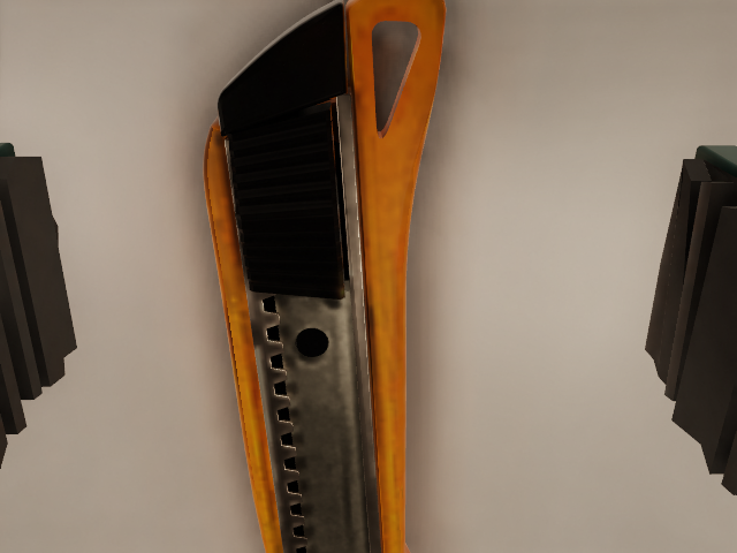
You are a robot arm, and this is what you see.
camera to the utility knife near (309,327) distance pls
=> Roughly 4.6 inches.
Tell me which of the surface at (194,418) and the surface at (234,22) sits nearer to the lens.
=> The nearer one is the surface at (234,22).
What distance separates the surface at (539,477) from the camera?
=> Depth: 5.9 inches.
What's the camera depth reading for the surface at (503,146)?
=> Approximately 4.7 inches.
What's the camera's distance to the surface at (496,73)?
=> Close to 4.5 inches.
